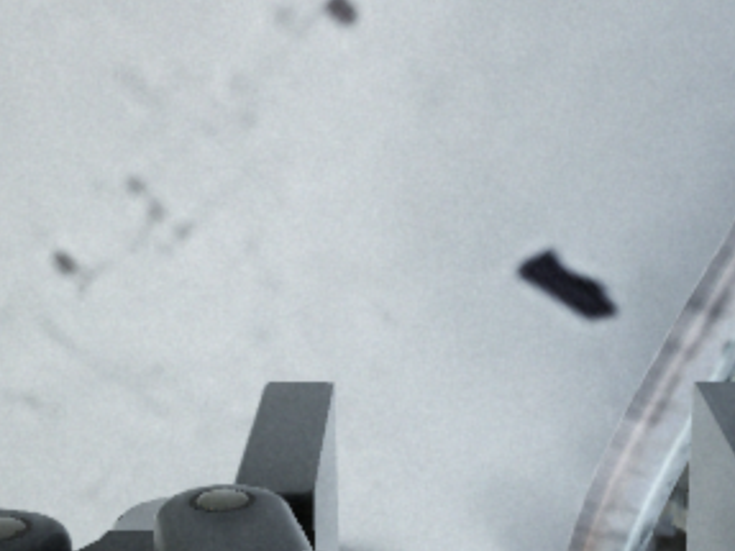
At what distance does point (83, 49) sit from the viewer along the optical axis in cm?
30.5

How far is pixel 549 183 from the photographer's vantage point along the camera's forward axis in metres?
0.31

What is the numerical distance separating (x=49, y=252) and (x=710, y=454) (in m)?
0.17

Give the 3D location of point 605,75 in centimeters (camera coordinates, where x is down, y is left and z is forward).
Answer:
(-3.7, -4.4, 30.2)

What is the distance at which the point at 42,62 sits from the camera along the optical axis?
1.003 feet

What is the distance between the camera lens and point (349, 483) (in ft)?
1.05

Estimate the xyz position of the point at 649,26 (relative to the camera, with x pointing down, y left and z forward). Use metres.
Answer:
(-0.046, -0.052, 0.300)

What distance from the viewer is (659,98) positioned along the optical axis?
0.992ft

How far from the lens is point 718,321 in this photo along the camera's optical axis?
24.4cm

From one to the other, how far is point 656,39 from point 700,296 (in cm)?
7.2

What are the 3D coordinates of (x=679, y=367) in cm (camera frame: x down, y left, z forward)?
(1.4, -4.7, 24.6)

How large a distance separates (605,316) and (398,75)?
61 mm

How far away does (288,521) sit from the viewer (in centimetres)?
13.7

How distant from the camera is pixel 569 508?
320 millimetres

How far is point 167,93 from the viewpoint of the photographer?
12.04 inches
